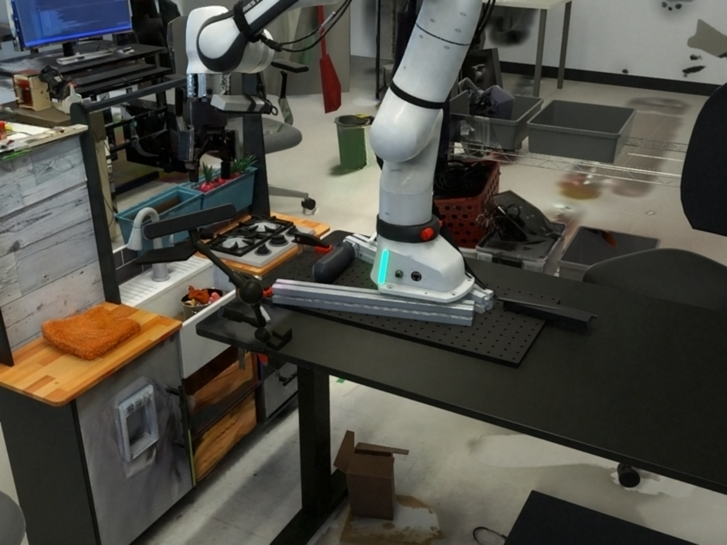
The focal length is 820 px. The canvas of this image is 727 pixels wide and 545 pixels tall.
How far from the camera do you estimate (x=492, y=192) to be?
3.323 metres

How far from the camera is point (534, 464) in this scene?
7.966ft

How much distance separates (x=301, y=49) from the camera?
1449 millimetres

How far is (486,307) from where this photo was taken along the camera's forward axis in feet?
5.748

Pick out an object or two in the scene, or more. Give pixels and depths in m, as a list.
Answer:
- dark gray cylinder (321, 268): 1.835 m
- orange towel (90, 327): 1.953 m
- carton (376, 496): 2.147 m
- gray faucet (133, 242): 2.089 m

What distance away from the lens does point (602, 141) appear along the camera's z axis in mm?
2693

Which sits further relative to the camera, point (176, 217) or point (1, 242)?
point (1, 242)

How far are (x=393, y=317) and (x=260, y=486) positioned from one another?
0.881m

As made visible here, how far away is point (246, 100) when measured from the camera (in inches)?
64.23

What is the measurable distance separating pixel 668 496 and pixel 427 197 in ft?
4.076

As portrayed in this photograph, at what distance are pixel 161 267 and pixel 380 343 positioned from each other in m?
0.820

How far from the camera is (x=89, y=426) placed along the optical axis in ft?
6.013

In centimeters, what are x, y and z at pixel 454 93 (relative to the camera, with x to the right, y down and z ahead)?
(36.2, -71.2, 325.6)

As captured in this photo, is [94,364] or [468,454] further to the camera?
[468,454]

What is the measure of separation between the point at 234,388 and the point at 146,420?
1.137 feet

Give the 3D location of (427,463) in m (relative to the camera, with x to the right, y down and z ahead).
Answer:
(0.190, 0.567, 2.432)

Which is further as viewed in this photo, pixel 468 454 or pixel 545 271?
pixel 545 271

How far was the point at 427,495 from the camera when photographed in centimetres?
230.4
